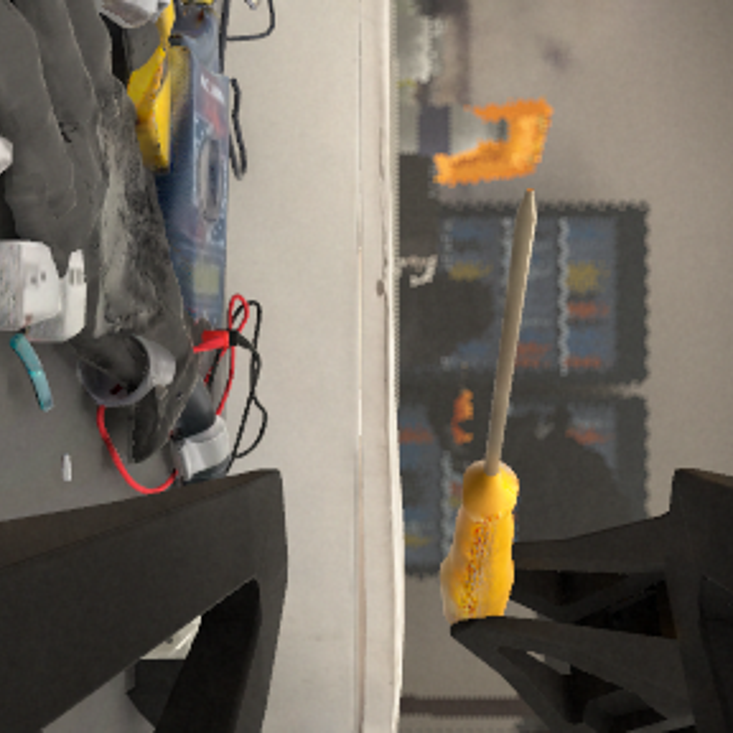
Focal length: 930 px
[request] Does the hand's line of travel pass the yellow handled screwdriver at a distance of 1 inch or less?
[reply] No
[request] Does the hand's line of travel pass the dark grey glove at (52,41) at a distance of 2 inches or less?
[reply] No
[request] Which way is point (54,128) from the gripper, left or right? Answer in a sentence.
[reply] Compared with the jaws, point (54,128) is off to the left.
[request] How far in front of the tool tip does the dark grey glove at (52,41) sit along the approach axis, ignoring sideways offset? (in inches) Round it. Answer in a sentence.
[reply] Along the tool axis, the dark grey glove at (52,41) sits beyond the tool tip by 10 inches.
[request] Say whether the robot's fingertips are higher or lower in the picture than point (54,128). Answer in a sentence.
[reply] In the picture, the robot's fingertips appear lower than point (54,128).
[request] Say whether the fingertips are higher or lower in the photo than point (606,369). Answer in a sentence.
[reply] The fingertips are lower in the photo.
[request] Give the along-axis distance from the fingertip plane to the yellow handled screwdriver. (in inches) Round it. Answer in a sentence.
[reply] Along the gripper's pointing direction, the yellow handled screwdriver lies ahead of the fingertips by 5 inches.
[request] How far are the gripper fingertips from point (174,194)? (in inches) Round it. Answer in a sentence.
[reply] Point (174,194) lies roughly 15 inches from the fingertips.
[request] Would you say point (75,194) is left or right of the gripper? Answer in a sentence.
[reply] To bring the tool in line with point (75,194), nudge it left.
